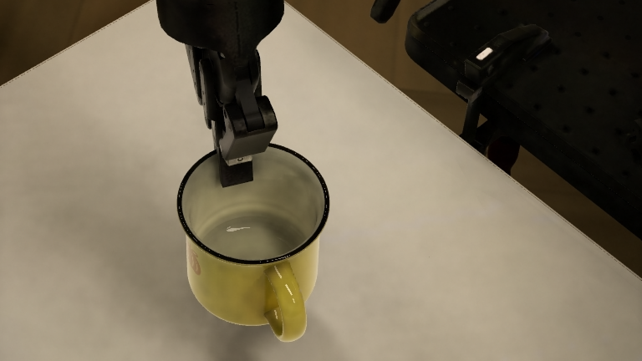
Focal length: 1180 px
| the yellow cup at 272,276 camera depth (millimetres) | 725 |
| distance the spot at pixel 482,87 to the yellow cup at 272,276 (millimetres) | 288 |
| farther of the spot at pixel 73,75 and the spot at pixel 293,219 | spot at pixel 73,75 |
| estimated 3D distance, the spot at pixel 73,75 to the spot at pixel 212,213 (millimetres) | 244 |
| deeper object, the spot at pixel 212,213 vs the spot at pixel 477,128 | spot at pixel 477,128 |
| est. distance the spot at pixel 293,219 to the spot at pixel 477,128 (millimetres) | 255 |
